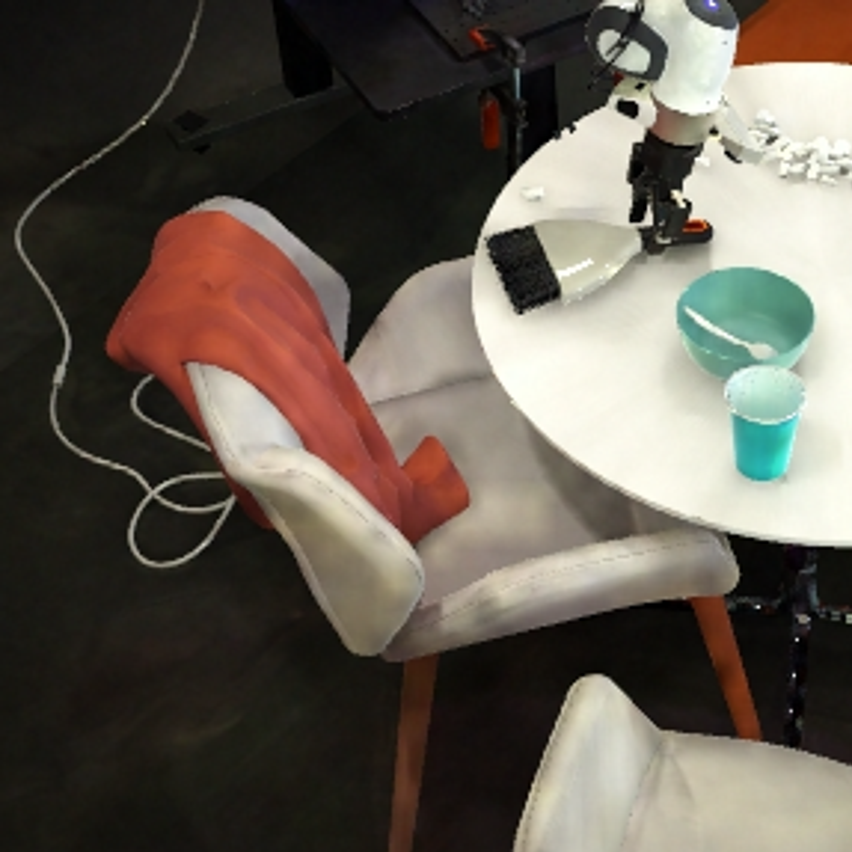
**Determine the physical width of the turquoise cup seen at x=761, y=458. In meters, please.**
0.08 m.

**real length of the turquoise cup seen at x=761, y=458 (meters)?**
0.13 m.

